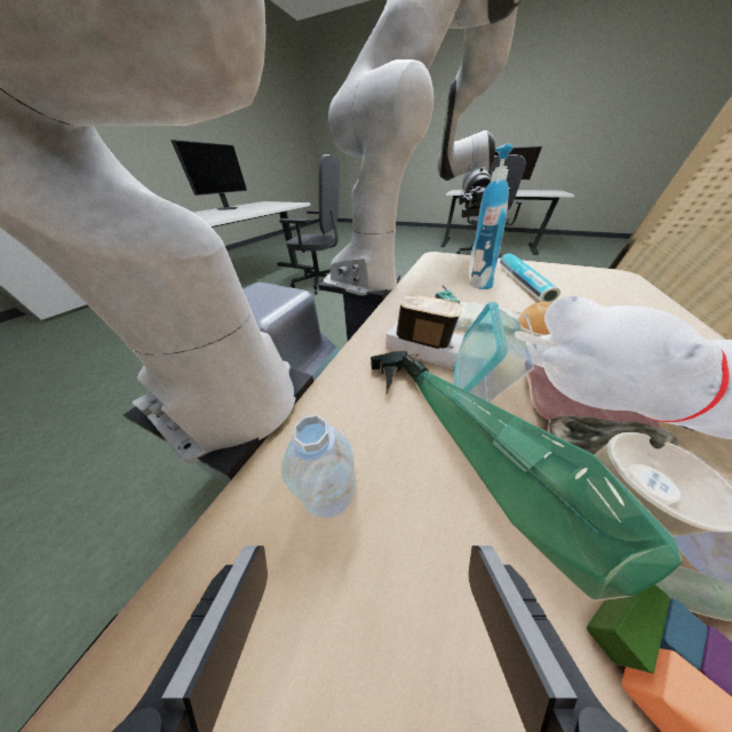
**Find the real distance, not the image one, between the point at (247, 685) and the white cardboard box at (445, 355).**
roughly 0.392 metres

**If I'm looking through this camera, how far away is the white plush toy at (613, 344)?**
roughly 0.219 metres

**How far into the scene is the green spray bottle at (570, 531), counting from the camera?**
roughly 0.156 metres

